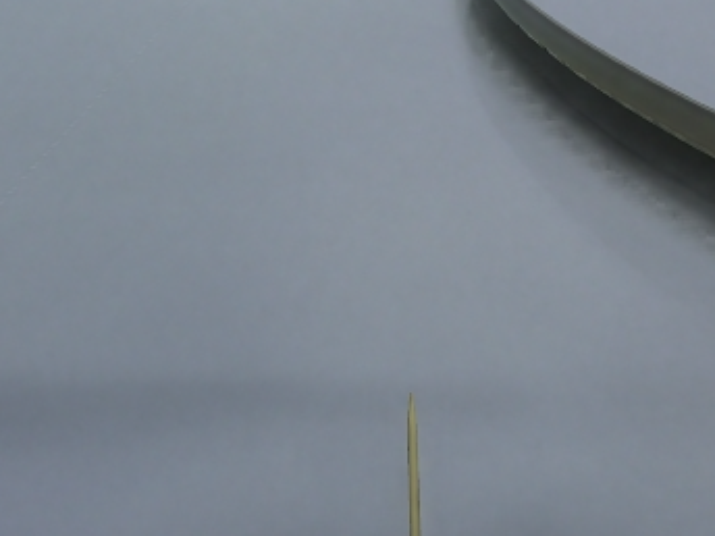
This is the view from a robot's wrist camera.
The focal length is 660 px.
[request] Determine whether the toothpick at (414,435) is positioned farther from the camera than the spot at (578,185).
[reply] No
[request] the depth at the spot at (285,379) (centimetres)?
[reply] Approximately 13.5 centimetres
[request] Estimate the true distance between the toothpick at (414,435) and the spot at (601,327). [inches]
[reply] Approximately 2.0 inches
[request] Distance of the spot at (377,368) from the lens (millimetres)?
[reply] Approximately 136 millimetres
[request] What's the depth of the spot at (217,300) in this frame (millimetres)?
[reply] Approximately 155 millimetres
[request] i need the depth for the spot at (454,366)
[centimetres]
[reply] Approximately 13.6 centimetres
